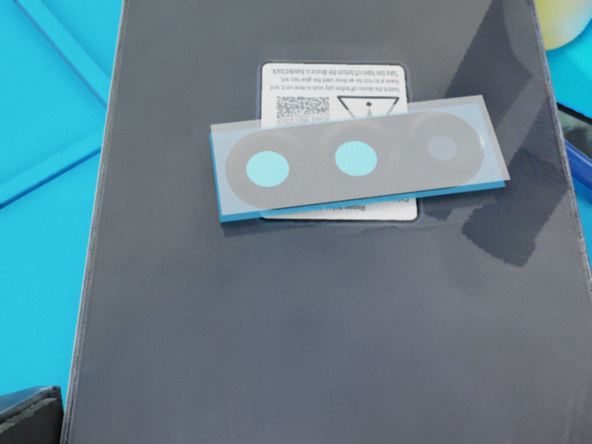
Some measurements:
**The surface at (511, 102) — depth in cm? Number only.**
12.1

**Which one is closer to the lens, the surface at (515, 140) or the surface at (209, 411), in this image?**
surface at (209, 411)

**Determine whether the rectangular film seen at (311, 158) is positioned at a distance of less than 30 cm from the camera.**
Yes

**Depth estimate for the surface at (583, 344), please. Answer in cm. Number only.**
10.2

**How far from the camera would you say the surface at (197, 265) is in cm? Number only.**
10.6

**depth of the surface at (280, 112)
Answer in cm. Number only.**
11.9

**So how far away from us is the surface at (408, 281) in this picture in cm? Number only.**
10.6

